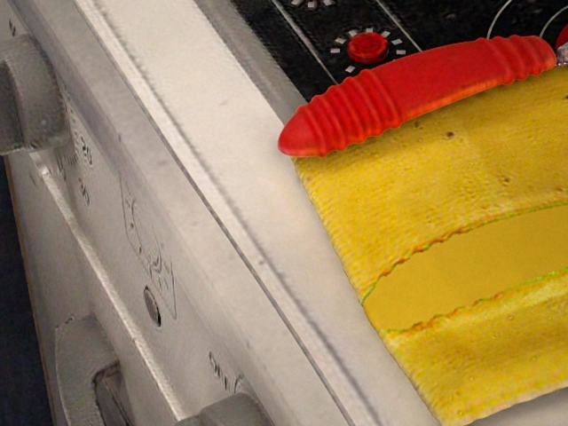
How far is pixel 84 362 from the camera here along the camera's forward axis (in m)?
0.63

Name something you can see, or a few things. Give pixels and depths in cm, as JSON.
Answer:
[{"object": "red handled utensil", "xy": [445, 67], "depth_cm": 47.9}]

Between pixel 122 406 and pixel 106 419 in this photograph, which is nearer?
pixel 122 406

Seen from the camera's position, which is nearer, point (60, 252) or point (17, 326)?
point (60, 252)

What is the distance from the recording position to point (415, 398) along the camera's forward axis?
42.4 cm

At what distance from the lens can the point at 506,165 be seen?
471 mm

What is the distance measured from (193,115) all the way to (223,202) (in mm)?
38

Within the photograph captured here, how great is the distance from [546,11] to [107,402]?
0.25 metres

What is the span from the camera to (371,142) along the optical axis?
479mm

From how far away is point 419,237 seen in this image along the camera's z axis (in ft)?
1.49

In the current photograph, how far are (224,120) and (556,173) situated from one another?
98 millimetres

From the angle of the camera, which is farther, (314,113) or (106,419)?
(106,419)

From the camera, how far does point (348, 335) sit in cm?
44.0

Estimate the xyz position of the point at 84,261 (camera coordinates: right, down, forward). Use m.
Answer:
(-0.072, 0.018, 0.632)

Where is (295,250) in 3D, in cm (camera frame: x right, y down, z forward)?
(0.3, 1.0, 46.2)

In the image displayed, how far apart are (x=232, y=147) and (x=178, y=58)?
0.04 meters

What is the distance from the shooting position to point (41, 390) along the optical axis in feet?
3.23

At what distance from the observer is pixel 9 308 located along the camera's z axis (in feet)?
3.06
